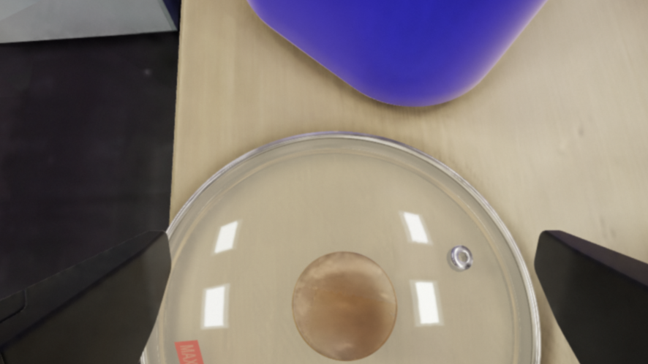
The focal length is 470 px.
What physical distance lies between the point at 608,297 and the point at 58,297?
3.71 inches

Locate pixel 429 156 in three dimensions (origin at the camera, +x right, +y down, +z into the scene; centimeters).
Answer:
(5.0, -1.2, 22.2)

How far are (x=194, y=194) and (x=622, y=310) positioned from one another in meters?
0.174

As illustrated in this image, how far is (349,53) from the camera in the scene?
20.9 cm

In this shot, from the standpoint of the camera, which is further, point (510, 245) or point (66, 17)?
point (66, 17)

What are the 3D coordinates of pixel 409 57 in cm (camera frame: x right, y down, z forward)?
(3.4, -5.0, 18.8)

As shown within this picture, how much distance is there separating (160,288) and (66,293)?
30mm

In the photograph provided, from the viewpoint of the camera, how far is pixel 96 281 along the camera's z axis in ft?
0.257

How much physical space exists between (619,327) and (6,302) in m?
0.102

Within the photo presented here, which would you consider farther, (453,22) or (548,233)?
(453,22)

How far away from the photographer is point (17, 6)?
3.256 feet

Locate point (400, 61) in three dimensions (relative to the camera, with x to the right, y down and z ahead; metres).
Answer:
(0.031, -0.049, 0.192)

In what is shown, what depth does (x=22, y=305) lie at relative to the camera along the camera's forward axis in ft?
0.229

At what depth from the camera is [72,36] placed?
1.107 meters

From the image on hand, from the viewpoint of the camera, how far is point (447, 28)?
0.544ft

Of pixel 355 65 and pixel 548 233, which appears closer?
pixel 548 233

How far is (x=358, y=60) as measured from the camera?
208 millimetres

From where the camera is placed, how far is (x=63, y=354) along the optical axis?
2.76 inches

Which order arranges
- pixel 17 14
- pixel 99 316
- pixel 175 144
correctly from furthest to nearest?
1. pixel 17 14
2. pixel 175 144
3. pixel 99 316

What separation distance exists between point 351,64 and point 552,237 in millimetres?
136

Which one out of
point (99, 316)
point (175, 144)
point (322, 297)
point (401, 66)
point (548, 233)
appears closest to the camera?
point (99, 316)

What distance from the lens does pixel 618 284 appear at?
0.273 feet
